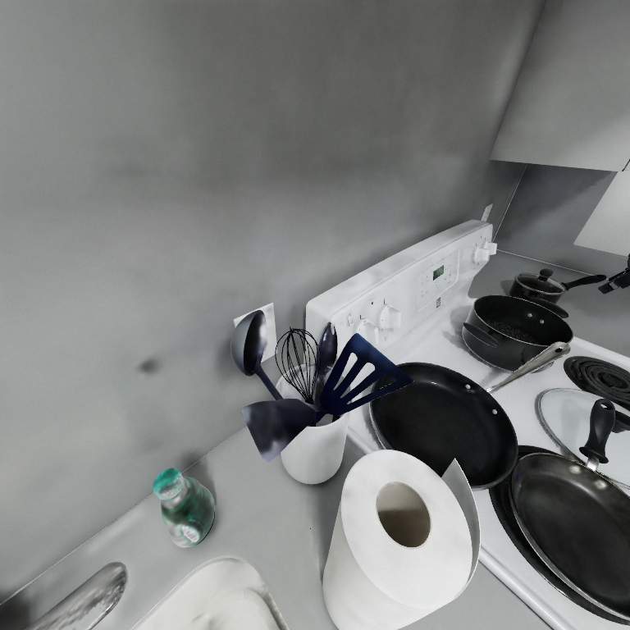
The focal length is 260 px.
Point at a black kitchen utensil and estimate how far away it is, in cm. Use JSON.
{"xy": [284, 421], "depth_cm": 27.6}
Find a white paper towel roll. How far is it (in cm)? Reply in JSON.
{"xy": [400, 522], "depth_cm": 23.8}
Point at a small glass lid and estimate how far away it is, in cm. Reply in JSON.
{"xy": [551, 285], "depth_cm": 89.8}
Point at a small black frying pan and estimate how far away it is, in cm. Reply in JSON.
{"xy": [575, 534], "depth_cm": 40.8}
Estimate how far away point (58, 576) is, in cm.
36.0
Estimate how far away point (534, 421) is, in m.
0.58
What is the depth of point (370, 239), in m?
0.54
